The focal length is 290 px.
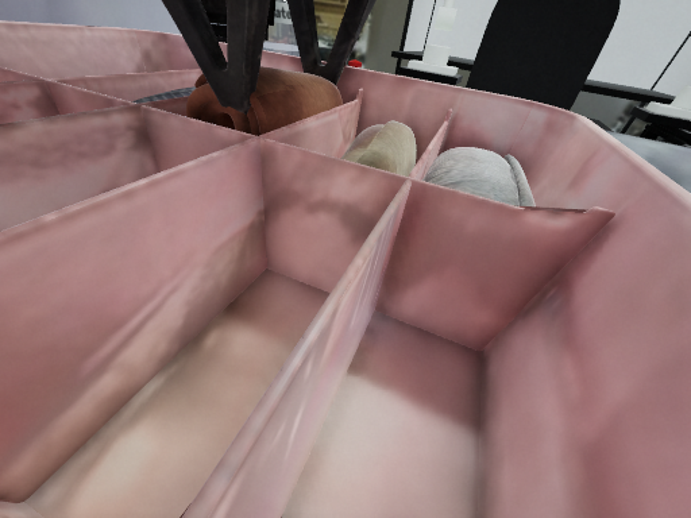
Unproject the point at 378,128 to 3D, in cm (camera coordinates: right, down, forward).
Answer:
(2.0, -7.7, 16.9)

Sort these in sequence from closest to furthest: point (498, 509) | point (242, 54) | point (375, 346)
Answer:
point (498, 509) < point (242, 54) < point (375, 346)

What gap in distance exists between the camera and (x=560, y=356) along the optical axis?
77 mm

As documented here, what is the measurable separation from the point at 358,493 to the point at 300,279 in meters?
0.088

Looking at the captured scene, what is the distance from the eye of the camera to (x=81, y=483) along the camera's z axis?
7.7cm

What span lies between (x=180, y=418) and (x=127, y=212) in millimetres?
66

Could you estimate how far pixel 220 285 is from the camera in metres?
0.117

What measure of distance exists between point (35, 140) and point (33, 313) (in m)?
0.073

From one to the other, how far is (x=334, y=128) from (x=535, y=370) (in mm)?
150

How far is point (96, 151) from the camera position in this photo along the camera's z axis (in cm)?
11.2

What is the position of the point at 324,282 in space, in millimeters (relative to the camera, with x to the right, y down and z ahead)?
(-10, 11, 139)

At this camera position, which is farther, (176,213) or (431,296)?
(431,296)

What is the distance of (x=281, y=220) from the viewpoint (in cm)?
12.7

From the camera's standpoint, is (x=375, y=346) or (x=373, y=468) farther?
(x=375, y=346)

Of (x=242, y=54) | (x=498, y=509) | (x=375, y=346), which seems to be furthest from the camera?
(x=375, y=346)

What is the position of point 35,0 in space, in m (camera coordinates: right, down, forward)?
(-0.336, -0.280, 0.309)

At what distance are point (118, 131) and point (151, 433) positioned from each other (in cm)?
11.5

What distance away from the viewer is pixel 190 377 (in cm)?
10.2

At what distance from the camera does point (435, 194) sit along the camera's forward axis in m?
0.094

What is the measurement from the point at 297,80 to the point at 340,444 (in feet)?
0.501

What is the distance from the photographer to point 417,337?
127 mm

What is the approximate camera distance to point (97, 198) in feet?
0.210

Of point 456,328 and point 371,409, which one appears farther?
point 456,328
